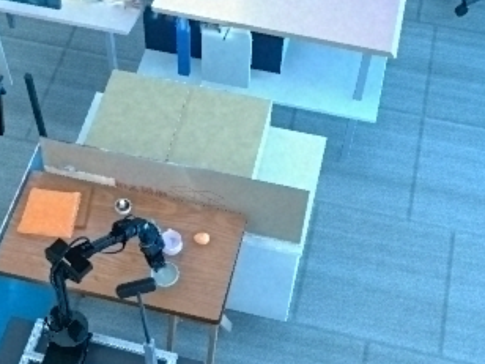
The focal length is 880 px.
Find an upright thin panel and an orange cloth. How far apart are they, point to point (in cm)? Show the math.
Upright thin panel: at (103, 166), depth ≈ 244.4 cm
Orange cloth: at (40, 215), depth ≈ 245.3 cm
Offset across the image ≈ 22.2 cm
Depth offset = 245.3 - 244.4 = 0.9 cm
Straight-line distance = sqrt(offset across the image^2 + depth offset^2) = sqrt(22.2^2 + 0.9^2) = 22.2 cm
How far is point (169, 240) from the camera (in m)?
2.410
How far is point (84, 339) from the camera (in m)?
2.185
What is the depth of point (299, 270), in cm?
313.9
